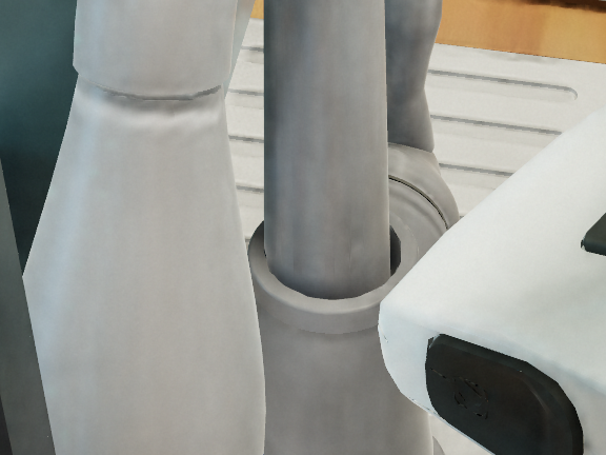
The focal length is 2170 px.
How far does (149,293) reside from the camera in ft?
0.912

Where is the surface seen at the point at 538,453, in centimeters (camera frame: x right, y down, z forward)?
(3.4, 3.3, 31.7)

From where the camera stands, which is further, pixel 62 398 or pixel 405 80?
pixel 405 80

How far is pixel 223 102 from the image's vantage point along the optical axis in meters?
0.281

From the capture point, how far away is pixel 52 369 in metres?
0.283

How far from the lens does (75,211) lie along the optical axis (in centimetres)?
27.9

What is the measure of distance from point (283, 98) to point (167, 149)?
0.334 feet

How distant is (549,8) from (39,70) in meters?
0.244

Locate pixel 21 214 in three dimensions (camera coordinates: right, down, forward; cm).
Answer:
(-5.3, -0.2, 40.7)

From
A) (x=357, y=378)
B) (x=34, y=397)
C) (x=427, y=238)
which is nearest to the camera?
(x=34, y=397)

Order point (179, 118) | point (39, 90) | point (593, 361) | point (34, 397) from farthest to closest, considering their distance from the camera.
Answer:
point (39, 90), point (593, 361), point (179, 118), point (34, 397)

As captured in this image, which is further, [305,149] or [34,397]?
[305,149]

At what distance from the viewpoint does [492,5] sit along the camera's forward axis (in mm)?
588

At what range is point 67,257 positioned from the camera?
0.280m

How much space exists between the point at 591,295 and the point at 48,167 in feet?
0.405

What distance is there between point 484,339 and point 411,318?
1.5 centimetres

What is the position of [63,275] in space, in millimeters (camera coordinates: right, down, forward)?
(-31, 6, 281)

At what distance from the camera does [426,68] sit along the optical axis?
0.441m

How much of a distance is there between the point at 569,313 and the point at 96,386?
0.230ft

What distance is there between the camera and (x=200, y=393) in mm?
284

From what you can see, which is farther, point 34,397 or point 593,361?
point 593,361

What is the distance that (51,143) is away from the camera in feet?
1.273

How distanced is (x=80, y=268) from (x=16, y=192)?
0.126m
